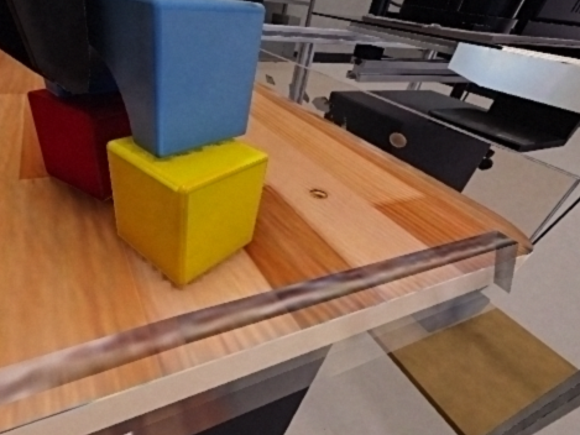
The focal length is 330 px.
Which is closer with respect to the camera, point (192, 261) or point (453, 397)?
point (192, 261)

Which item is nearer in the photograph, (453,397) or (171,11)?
(171,11)

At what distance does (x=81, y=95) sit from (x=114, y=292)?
64 millimetres

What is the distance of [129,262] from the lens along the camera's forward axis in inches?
3.16

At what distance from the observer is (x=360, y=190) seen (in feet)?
0.475

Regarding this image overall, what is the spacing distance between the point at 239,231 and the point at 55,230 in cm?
5.4

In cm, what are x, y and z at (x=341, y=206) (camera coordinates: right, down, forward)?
(1.7, -0.3, 13.0)

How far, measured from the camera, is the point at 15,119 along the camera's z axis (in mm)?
136

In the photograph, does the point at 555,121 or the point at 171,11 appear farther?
the point at 555,121

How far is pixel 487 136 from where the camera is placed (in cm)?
22.8

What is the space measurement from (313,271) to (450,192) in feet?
0.305

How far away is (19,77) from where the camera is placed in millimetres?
186

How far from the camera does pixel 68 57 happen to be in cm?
5.9

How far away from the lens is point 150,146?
6.8cm

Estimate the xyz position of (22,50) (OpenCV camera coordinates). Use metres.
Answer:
(-0.061, -0.038, 0.066)

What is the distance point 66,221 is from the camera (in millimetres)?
87

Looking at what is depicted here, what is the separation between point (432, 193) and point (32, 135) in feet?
0.579
